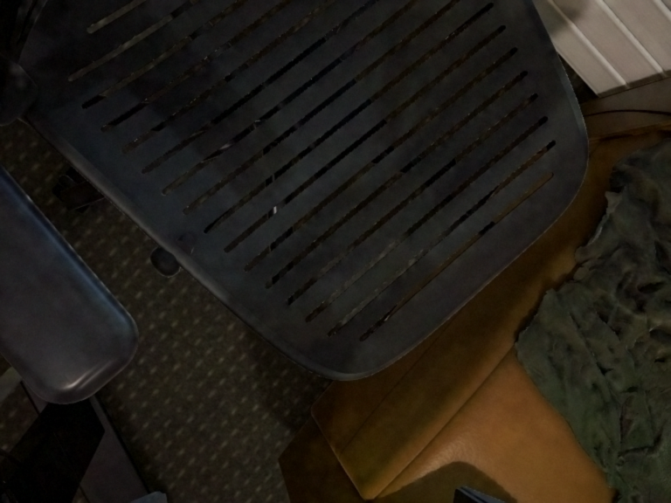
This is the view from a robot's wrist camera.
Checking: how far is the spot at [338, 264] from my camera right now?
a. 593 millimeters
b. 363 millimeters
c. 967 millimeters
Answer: a. 593 millimeters
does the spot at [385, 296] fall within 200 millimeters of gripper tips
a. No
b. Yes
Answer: a. No
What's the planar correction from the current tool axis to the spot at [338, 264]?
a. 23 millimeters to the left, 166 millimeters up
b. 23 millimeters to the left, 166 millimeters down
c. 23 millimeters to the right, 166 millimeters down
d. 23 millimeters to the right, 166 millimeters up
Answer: c. 23 millimeters to the right, 166 millimeters down
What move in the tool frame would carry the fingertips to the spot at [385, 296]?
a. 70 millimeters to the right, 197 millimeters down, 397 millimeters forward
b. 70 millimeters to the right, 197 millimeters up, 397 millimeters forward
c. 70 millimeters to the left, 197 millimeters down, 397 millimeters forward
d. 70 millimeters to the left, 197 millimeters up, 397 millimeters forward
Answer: a. 70 millimeters to the right, 197 millimeters down, 397 millimeters forward
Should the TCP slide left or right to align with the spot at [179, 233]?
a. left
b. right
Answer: a. left
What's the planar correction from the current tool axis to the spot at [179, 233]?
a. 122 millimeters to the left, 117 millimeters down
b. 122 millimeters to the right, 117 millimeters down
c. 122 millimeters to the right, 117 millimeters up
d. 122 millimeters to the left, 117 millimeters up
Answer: a. 122 millimeters to the left, 117 millimeters down
